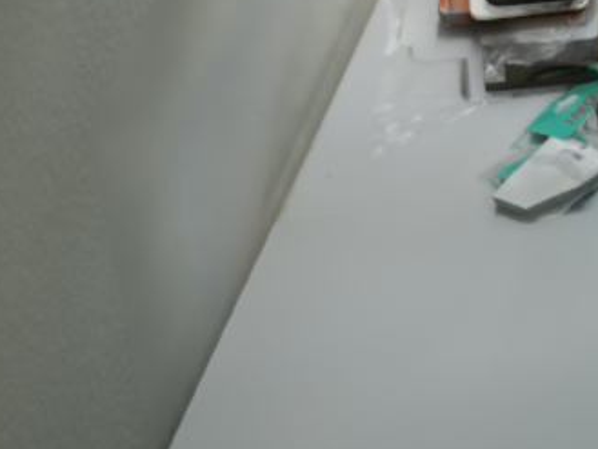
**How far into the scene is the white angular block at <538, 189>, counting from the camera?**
3.40 meters.

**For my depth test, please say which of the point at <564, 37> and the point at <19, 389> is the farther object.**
The point at <564, 37>.

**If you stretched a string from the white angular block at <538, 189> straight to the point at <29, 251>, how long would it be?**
0.54 meters.

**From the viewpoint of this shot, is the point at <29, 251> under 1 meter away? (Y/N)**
N.

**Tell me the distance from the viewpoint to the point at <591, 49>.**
3.50 meters.

